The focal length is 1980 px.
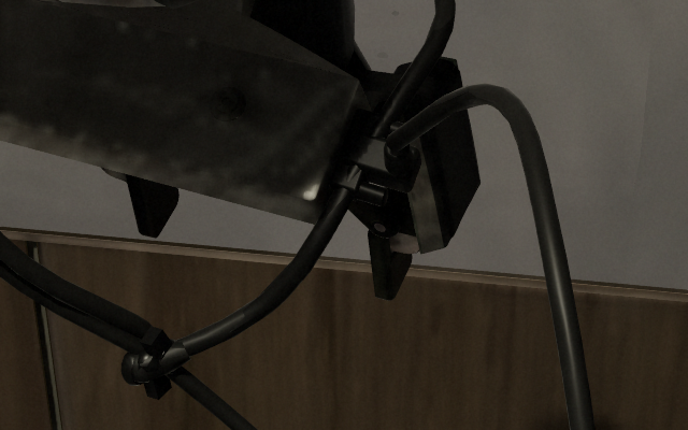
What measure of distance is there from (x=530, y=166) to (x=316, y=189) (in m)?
0.117

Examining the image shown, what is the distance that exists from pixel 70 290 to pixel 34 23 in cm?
8.1

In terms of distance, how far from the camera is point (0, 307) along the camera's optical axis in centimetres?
127.5

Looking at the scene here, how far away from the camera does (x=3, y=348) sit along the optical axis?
129.8 cm

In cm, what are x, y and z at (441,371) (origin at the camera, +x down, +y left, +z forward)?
(9.9, -6.2, 124.9)

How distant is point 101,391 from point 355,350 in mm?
180

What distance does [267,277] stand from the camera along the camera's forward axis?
1224 mm

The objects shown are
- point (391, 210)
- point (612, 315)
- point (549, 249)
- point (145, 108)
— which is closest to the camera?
point (549, 249)

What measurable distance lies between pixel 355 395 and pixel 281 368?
51mm

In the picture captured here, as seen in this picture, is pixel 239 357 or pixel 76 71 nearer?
pixel 76 71

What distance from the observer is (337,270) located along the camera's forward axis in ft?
3.974

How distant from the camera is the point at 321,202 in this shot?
1.707ft

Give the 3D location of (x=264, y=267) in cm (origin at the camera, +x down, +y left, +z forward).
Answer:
(3.2, 4.9, 121.9)

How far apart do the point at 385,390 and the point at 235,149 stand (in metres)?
0.758

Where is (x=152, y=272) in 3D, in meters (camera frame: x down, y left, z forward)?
(0.036, 0.120, 1.236)

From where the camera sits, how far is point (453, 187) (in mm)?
641

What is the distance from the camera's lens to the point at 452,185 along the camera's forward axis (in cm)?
63.9

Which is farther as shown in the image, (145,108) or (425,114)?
(145,108)

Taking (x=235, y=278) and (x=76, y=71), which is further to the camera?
(x=235, y=278)

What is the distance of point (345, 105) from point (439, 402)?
762mm

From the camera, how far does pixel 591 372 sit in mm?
1230

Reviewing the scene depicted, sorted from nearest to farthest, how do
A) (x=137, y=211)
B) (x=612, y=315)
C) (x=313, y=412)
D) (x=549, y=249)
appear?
(x=549, y=249) < (x=137, y=211) < (x=612, y=315) < (x=313, y=412)

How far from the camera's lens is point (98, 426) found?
132.9 centimetres
